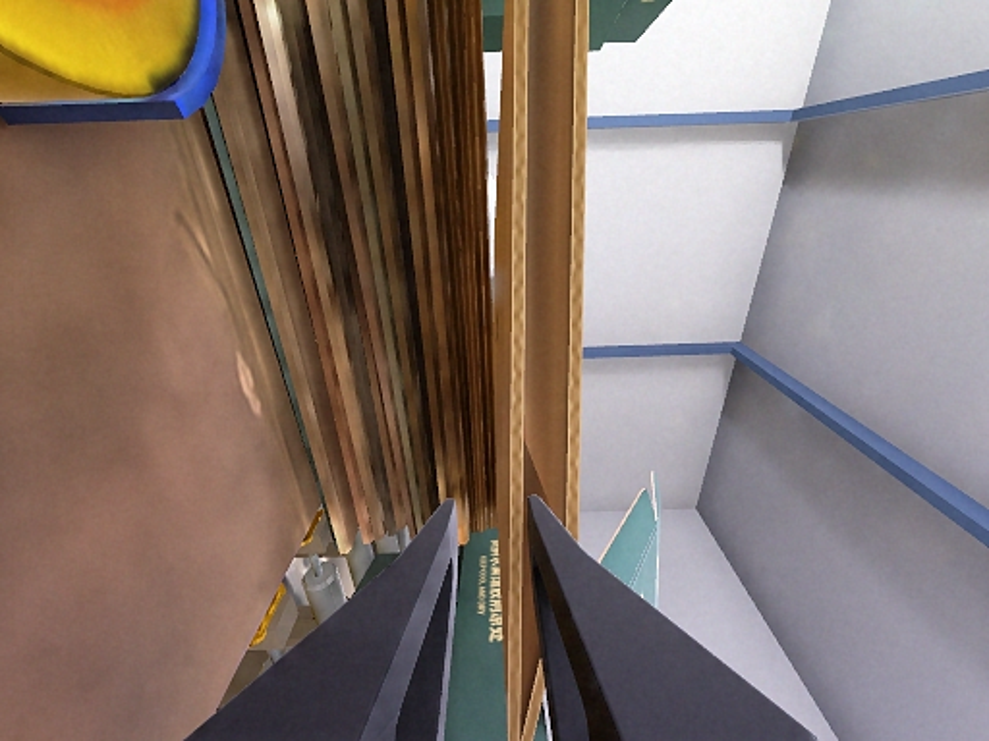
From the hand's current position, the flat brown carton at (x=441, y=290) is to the left.
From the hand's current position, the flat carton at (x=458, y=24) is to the left.
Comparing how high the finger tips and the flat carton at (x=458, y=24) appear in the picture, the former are lower.
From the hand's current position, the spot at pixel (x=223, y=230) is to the left.
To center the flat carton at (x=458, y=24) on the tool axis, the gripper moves 1.5cm to the left and 16.6cm up.
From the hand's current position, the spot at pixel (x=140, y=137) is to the left.
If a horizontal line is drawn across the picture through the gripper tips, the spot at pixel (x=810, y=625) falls below it.
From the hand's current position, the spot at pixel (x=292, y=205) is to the left.
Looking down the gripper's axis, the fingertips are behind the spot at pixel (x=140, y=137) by 11.4cm.
